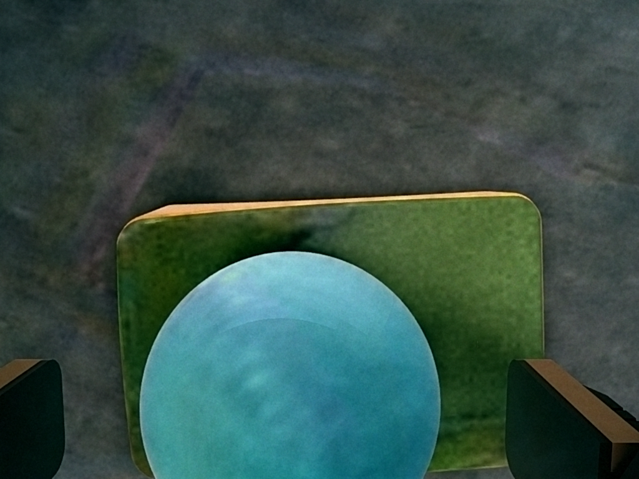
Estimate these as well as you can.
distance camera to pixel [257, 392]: 9.7 cm
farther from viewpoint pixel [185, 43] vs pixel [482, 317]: Pixel [185, 43]
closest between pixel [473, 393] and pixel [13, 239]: Pixel [473, 393]
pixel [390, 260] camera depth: 15.0 cm
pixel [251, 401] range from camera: 9.6 cm
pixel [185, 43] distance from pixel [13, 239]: 8.0 cm
